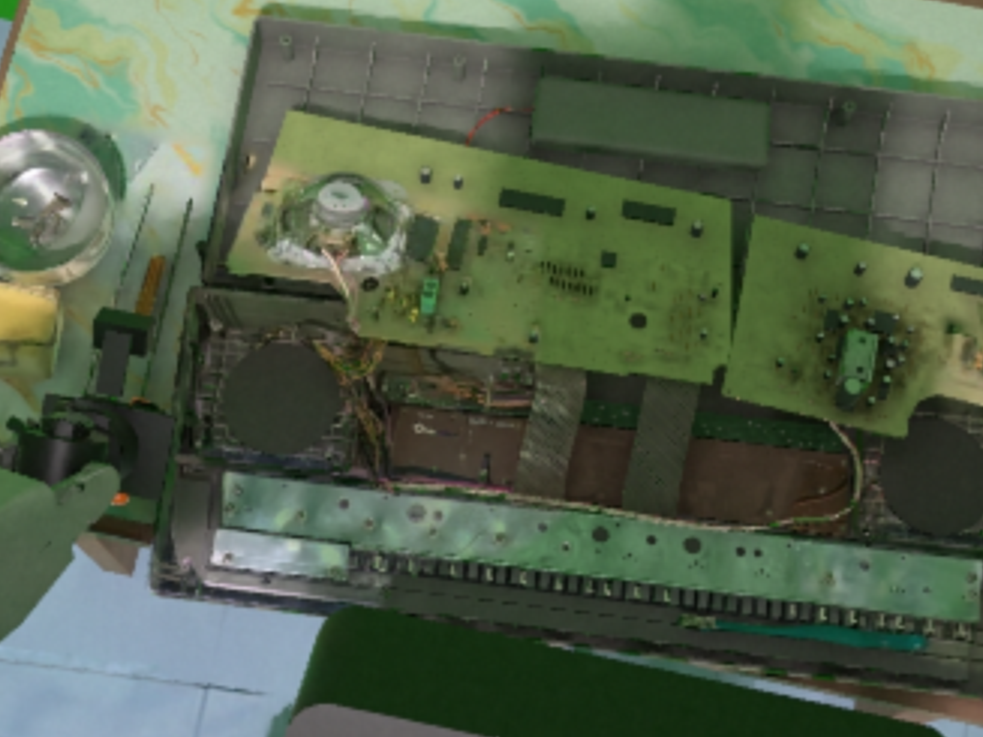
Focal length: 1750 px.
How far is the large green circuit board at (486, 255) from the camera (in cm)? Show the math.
Physical size ≈ 39.7 cm
Endpoints: (249, 207), (729, 305)
Size in pixels = √((729 - 249)² + (305 - 207)²) = 490 px
Distance = focal length · physical size / size in pixels = 1750 · 39.7 / 490 = 141.8 cm
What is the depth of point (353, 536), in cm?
138.1
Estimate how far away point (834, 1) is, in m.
1.546
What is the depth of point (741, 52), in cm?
153.2
